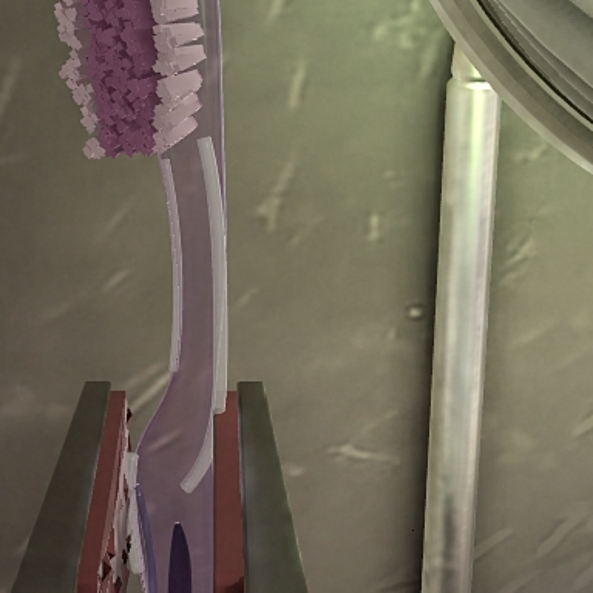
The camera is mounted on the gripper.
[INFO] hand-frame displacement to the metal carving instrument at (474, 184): right by 44 millimeters, up by 30 millimeters, forward by 28 millimeters
